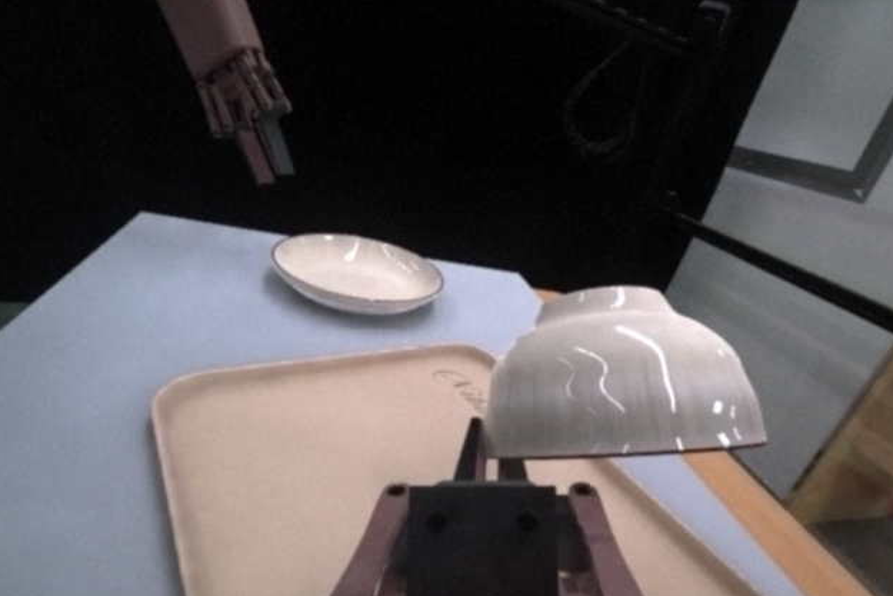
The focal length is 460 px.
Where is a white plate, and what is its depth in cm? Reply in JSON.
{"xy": [319, 259], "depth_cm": 54.7}
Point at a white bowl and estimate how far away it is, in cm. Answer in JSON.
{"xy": [629, 372], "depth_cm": 15.3}
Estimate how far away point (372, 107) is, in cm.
129.6
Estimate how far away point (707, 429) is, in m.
0.148
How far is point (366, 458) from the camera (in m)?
0.297
